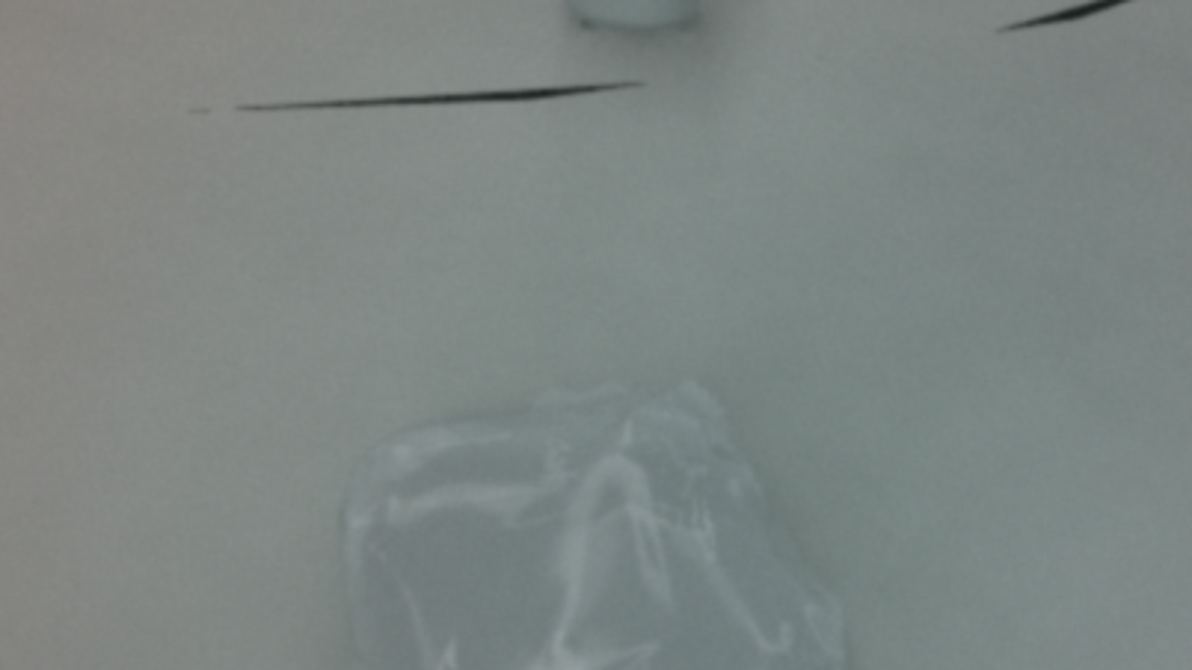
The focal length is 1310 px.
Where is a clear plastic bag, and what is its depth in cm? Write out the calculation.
Location: (662, 665)
Endpoints: (349, 651), (841, 606)
Size in pixels = sqrt((841 - 349)^2 + (651 - 606)^2) = 494 px
Actual size ≈ 11.4 cm
Depth = focal length * actual size / size in pixels = 1310 * 11.4 / 494 = 30.2 cm
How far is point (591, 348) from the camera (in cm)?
42.4
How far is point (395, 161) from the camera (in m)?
0.504
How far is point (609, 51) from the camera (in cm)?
59.6
